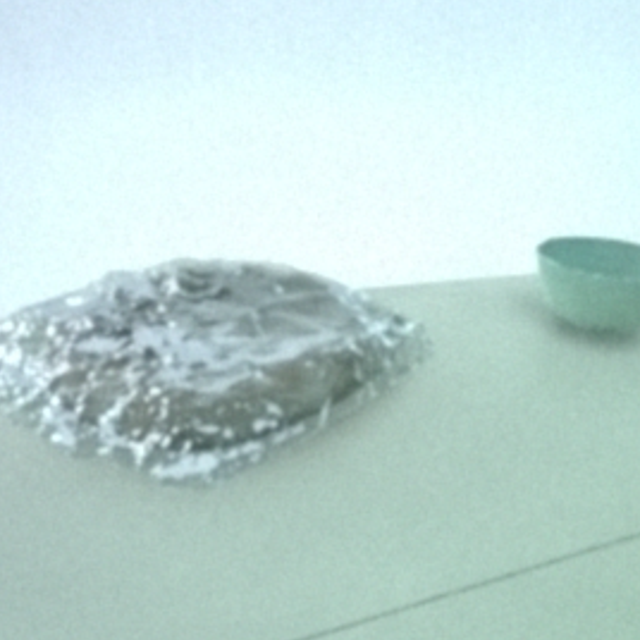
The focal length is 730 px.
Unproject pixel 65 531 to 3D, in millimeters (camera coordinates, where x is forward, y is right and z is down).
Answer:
(370, -118, 105)

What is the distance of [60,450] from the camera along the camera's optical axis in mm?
438

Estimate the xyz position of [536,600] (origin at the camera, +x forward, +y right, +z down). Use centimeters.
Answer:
(31.4, 10.0, 13.0)

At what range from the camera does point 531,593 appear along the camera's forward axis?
12.53 inches

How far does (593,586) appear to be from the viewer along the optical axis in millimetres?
321

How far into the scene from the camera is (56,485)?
1.330 ft

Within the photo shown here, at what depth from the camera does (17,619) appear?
31.6cm

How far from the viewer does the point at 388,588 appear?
1.066 feet

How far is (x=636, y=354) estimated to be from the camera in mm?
573

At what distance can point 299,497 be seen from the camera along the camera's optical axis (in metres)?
0.392

